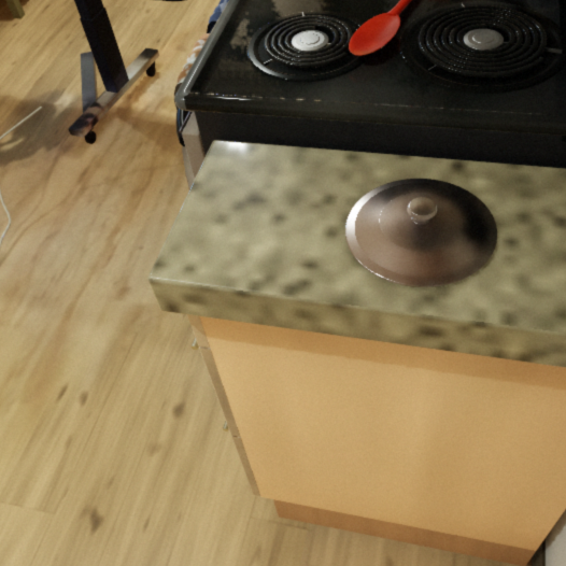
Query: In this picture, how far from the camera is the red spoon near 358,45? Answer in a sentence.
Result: The red spoon near 358,45 has a depth from the camera of 0.93 m.
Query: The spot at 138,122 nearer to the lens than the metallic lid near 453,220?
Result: no
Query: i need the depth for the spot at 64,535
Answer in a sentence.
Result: Along the camera's viewing axis, the spot at 64,535 is 1.44 m out.
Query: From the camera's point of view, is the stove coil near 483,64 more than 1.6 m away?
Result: no
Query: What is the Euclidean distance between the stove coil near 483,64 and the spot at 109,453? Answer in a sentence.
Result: The spot at 109,453 lies at a distance from the stove coil near 483,64 of about 1.22 m.
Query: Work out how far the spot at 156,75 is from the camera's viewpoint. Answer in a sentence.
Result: The z-distance from the camera to the spot at 156,75 is 2.63 m.
